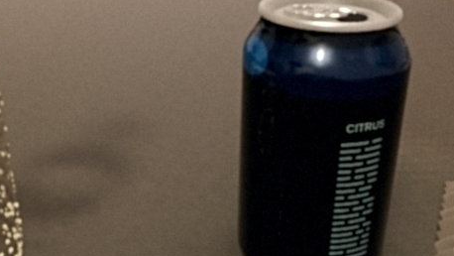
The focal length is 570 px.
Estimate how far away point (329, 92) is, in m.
0.20
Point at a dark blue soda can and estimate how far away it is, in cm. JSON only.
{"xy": [343, 43], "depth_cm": 19.9}
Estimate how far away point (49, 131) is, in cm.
40.0
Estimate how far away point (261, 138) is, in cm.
22.1
